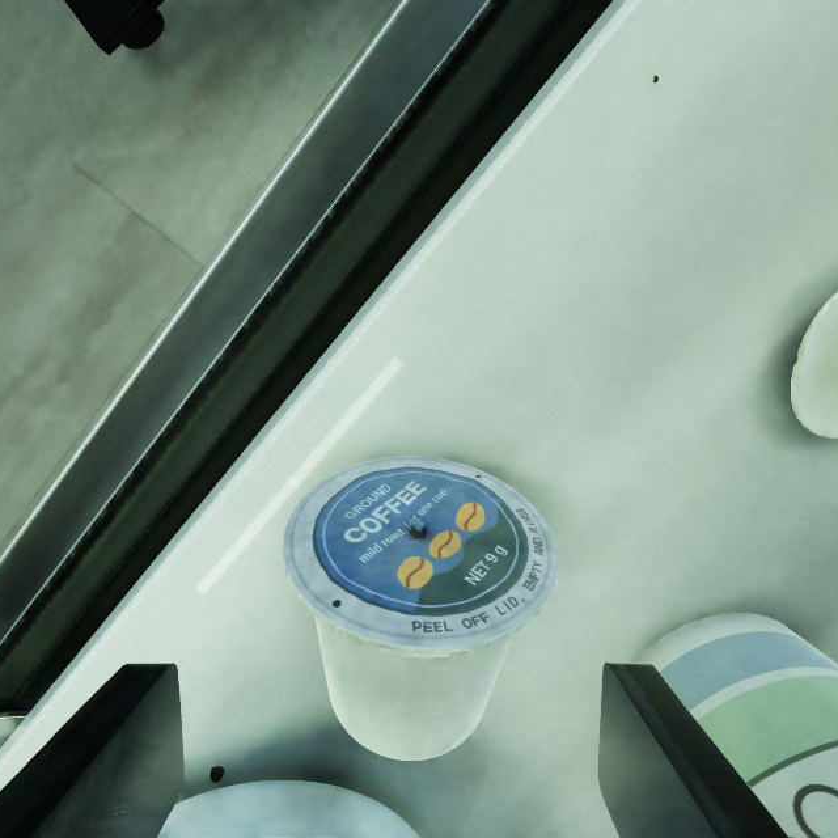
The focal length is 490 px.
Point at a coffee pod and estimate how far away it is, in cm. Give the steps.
Pixel: (448, 533)
Endpoints: (333, 708), (470, 466)
Span in pixels = √((470 - 333)² + (708 - 466)²) = 278 px
Actual span ≈ 5.6 cm
Distance = focal length · actual span / span in pixels = 490 · 5.6 / 278 = 9.9 cm
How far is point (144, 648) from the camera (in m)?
0.126
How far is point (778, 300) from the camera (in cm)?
11.0
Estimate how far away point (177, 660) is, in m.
0.128
